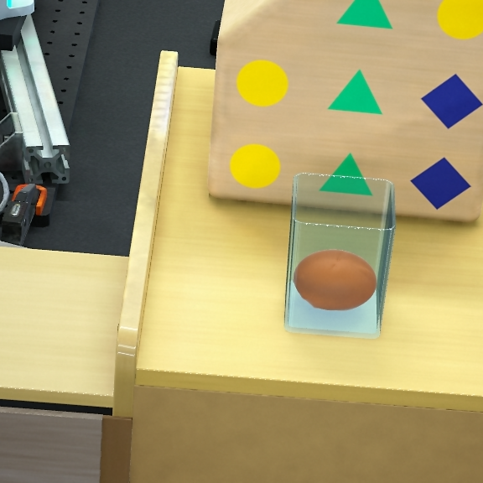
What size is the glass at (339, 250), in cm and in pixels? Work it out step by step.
Actual size ≈ 9.6 cm
Opposite edges: (333, 336), (346, 176)
Size in pixels = √((346 - 333)² + (336 - 176)²) = 161 px
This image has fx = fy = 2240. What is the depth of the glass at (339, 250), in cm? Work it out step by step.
Depth = focal length · actual size / size in pixels = 2240 · 9.6 / 161 = 133.6 cm
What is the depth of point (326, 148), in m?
1.417
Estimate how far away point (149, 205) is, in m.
1.397
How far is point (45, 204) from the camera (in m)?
1.990
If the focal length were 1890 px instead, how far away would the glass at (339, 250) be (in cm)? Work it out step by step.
Depth = focal length · actual size / size in pixels = 1890 · 9.6 / 161 = 112.7 cm
